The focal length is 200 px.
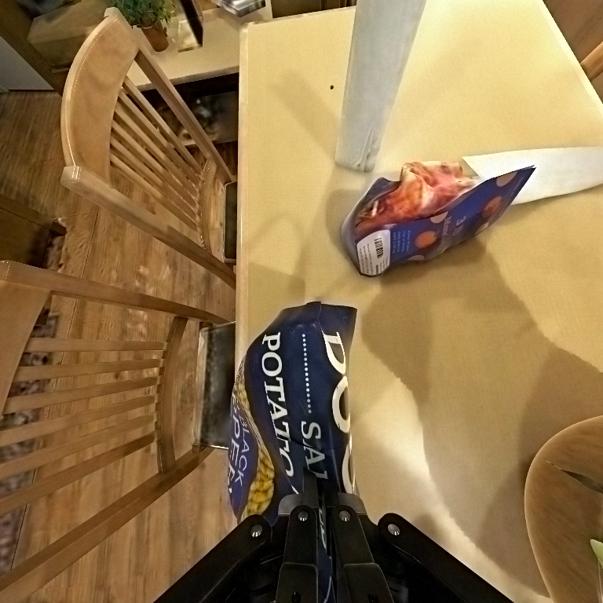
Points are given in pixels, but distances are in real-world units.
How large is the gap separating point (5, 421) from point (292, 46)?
2.142 metres

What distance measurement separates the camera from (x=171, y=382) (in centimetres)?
59.6

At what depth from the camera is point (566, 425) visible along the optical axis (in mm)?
282

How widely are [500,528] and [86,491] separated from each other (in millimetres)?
1647

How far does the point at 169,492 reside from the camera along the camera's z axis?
980 millimetres

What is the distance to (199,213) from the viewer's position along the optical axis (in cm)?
70.3

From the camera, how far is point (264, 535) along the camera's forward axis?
0.078 meters

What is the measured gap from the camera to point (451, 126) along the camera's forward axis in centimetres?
41.8

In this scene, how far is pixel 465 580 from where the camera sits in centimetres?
6.5

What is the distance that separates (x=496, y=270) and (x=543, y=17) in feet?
2.183

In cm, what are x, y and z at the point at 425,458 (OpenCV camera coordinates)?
(17.4, 22.0, 28.5)

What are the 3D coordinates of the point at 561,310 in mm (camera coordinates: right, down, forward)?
(406, 14, 319)

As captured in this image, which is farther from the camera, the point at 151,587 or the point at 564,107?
the point at 151,587

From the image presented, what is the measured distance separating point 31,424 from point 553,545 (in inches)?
26.55

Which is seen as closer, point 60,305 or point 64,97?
point 64,97

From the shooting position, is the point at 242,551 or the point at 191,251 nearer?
the point at 242,551

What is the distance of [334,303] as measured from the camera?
1.138 ft

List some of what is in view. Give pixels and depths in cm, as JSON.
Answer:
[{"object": "chair", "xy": [87, 138], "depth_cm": 37.5}, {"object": "white upright roll", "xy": [387, 41], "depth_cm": 23.6}]
